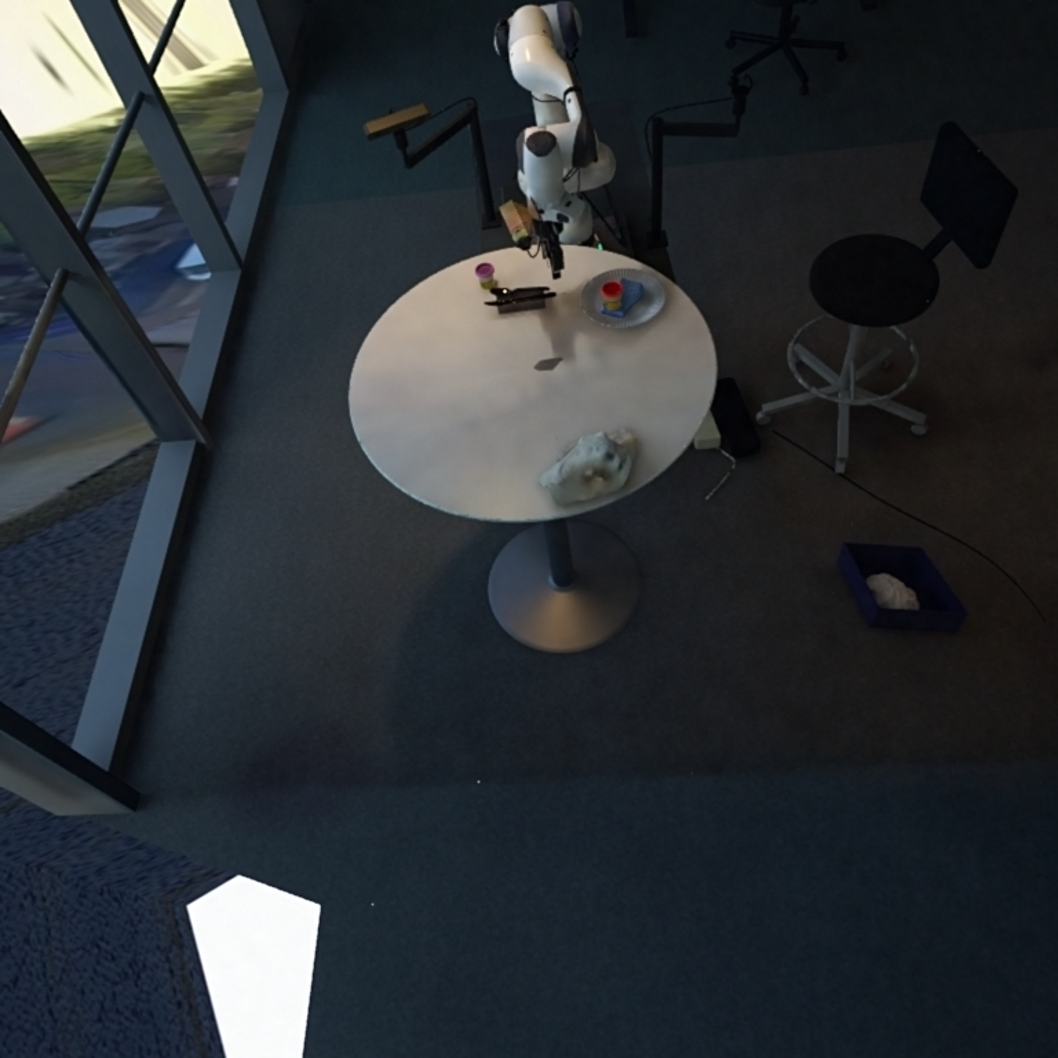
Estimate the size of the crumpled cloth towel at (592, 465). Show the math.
Actual size ~ 23.4 cm
Opposite edges: (539, 483), (636, 451)
Size in pixels = sqrt((636 - 539)**2 + (483 - 451)**2) = 102 px
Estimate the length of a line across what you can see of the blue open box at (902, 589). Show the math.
Actual size ~ 27.4 cm
Opposite edges: (900, 629), (905, 545)
Size in pixels = sqrt((905 - 900)**2 + (629 - 545)**2) = 84 px
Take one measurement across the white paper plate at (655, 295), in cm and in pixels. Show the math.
Actual size ~ 22.0 cm
Opposite edges: (580, 298), (666, 298)
Size in pixels = 666 - 580 = 86 px
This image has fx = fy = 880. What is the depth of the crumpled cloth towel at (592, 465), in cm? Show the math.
Depth = focal length * actual size / size in pixels = 880 * 23.4 / 102 = 201.9 cm
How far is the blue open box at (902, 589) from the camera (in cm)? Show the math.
Depth = focal length * actual size / size in pixels = 880 * 27.4 / 84 = 287.0 cm
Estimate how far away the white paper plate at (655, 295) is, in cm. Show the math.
Depth = focal length * actual size / size in pixels = 880 * 22.0 / 86 = 225.1 cm
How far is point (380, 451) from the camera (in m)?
2.102
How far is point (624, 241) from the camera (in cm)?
267.7
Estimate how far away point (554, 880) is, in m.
2.559
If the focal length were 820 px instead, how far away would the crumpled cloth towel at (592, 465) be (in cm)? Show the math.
Depth = focal length * actual size / size in pixels = 820 * 23.4 / 102 = 188.1 cm
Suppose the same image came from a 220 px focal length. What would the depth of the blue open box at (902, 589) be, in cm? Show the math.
Depth = focal length * actual size / size in pixels = 220 * 27.4 / 84 = 71.8 cm
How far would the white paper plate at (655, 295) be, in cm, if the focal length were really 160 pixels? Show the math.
Depth = focal length * actual size / size in pixels = 160 * 22.0 / 86 = 40.9 cm
